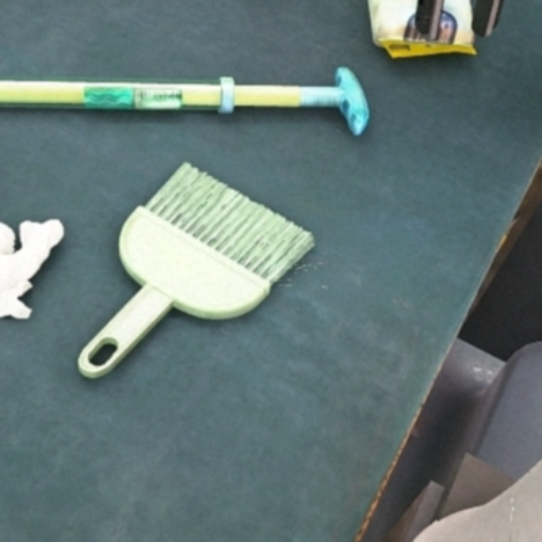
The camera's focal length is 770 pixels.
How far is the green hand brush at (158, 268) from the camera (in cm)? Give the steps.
Real size ≈ 9.5 cm
Endpoints: (120, 233), (213, 319)
Size in the image = √((213 - 120)² + (319 - 233)²) = 127 px
Distance from the camera = focal length · real size / size in the image = 770 · 9.5 / 127 = 57.6 cm
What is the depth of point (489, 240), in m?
0.623
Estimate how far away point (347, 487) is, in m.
0.489
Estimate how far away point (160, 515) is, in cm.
46.5
